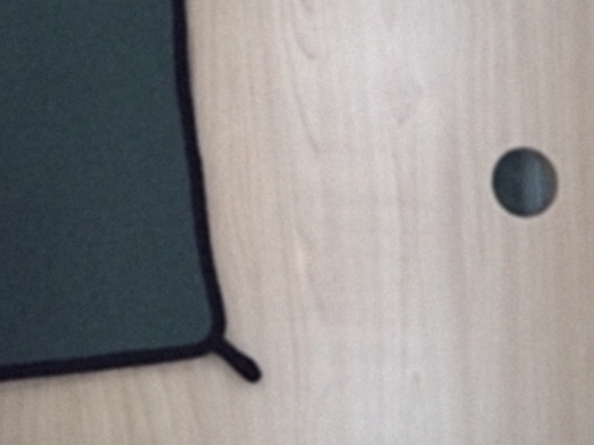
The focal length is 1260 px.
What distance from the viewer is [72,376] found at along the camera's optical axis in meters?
0.81

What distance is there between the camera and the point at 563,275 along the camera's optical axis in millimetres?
897

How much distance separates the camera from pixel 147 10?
0.82 meters

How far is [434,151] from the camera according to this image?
878 mm

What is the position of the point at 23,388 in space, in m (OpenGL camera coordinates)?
(-0.174, -0.105, -0.804)

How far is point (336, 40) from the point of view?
34.03 inches

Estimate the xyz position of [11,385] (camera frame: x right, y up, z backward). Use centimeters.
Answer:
(-18.2, -10.4, -80.2)

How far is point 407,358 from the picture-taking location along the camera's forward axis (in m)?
0.87

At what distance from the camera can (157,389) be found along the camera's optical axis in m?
0.82

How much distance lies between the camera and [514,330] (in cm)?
88.6

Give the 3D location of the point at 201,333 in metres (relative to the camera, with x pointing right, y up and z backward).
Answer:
(-0.062, -0.072, -0.822)

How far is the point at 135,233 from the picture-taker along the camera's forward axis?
2.690 ft
